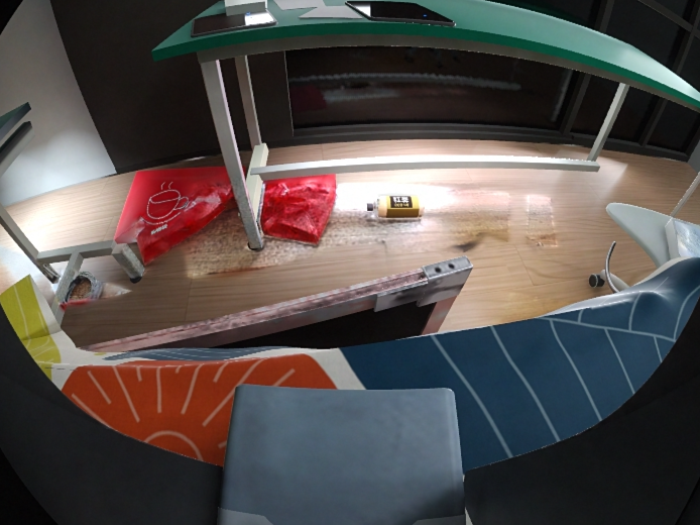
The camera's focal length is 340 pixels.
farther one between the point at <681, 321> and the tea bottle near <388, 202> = The tea bottle near <388, 202>.
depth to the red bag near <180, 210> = 3.9 ft.
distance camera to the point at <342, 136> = 5.3 ft.
